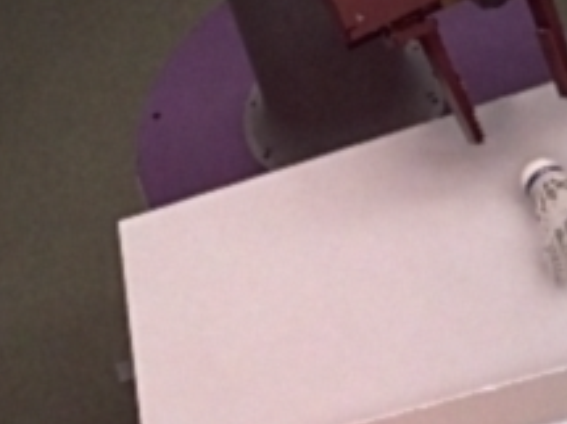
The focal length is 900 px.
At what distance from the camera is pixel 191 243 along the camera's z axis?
639 millimetres

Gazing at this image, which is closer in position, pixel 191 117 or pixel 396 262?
pixel 396 262

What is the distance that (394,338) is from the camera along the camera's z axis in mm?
561

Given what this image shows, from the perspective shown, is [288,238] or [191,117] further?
[191,117]

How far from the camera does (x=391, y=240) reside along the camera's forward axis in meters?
0.599

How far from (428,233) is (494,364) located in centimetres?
10.2

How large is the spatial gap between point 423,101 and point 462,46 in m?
0.111

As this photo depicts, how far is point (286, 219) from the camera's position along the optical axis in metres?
0.629

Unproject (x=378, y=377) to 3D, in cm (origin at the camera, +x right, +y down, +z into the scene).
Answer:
(5.9, 10.3, 54.9)

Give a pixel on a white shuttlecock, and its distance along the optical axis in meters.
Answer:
(552, 177), 0.565 meters

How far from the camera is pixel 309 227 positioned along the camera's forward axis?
621mm

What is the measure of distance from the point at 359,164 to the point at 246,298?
0.126m

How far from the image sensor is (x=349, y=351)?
1.850 ft

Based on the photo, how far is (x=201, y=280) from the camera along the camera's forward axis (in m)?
0.620

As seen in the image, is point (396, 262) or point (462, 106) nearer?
point (462, 106)

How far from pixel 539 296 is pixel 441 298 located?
2.30 inches

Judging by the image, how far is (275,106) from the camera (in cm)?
104.3

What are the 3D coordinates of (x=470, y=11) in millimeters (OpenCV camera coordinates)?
(235, -250, 1171)
